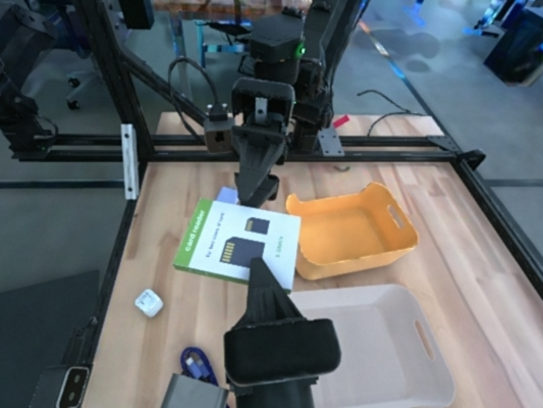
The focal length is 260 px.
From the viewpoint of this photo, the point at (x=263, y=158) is 28.1 cm away.
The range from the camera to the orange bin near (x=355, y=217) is 54.2 cm.
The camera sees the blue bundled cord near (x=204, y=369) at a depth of 35.3 cm.
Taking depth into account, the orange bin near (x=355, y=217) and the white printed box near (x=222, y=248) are 36.1 cm apart.
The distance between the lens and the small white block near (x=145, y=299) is 37.5 cm.
